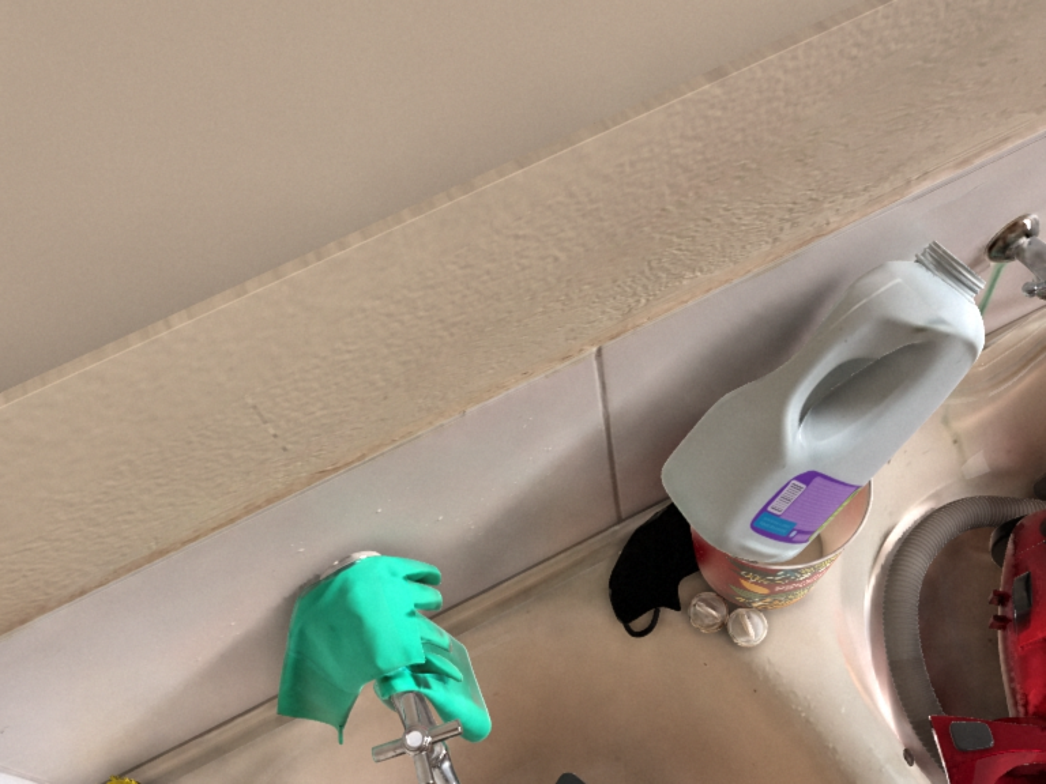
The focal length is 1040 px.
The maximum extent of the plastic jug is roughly 28.4 cm.
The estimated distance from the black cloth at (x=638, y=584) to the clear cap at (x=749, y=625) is 11.4 cm.
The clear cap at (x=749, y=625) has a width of 3.7 cm.
